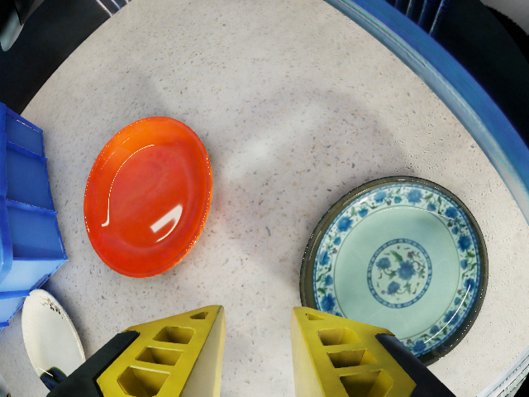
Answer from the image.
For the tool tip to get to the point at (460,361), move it 17 cm to the right, 11 cm down and 2 cm forward.
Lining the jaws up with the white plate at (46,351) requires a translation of 29 cm to the left and 20 cm down.
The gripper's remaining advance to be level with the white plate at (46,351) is 7 cm.
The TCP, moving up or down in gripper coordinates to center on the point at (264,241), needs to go 3 cm down.
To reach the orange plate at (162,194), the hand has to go left.
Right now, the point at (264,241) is 11 cm from the gripper tips.
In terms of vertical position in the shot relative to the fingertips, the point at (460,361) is further down.
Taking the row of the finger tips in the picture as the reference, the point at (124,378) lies below it.
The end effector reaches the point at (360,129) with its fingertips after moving 8 cm to the right, 6 cm up and 14 cm forward.
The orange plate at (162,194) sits 23 cm from the camera.
